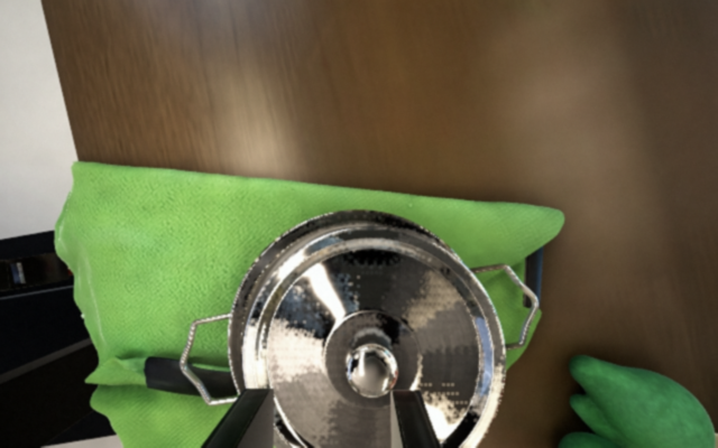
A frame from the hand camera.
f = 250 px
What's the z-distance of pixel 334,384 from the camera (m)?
0.090 meters

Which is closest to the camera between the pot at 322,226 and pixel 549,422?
The pot at 322,226

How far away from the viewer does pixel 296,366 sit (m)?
0.093 meters

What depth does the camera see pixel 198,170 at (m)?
0.133 meters

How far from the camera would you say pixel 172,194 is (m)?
0.124 meters

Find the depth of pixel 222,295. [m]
0.125 meters

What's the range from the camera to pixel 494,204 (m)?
0.120 meters

